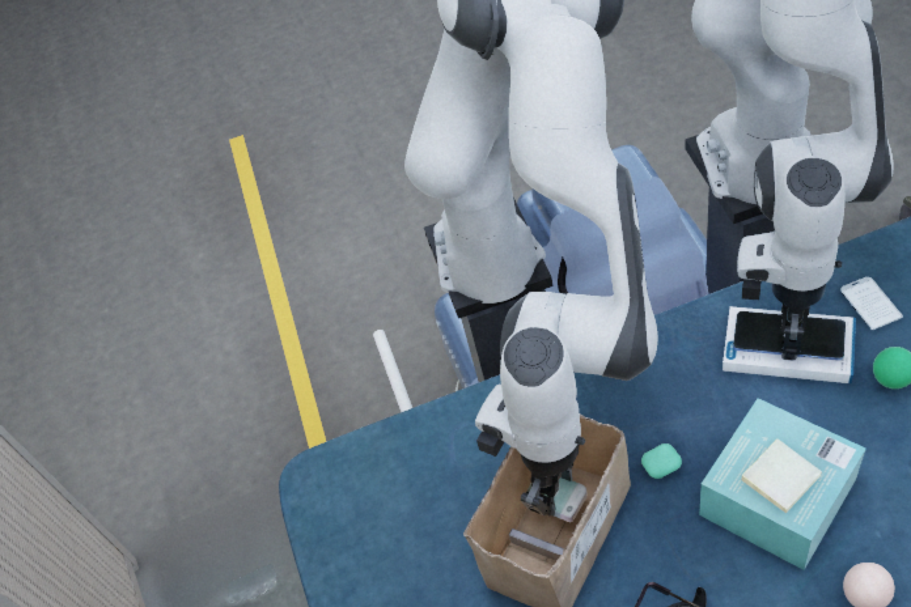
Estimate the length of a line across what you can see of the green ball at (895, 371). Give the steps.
Real size ≈ 6.1 cm
Edge pixels: (895, 346), (895, 388)
Size in the image = 388 - 346 = 42 px
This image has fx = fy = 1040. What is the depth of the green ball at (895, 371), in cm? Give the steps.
Distance from the camera = focal length × real size / size in the image = 1040 × 6.1 / 42 = 151.0 cm
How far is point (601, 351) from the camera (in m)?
1.234
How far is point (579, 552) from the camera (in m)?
1.387
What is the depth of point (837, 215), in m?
1.340
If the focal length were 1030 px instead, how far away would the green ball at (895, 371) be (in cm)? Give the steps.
Distance from the camera = focal length × real size / size in the image = 1030 × 6.1 / 42 = 149.6 cm
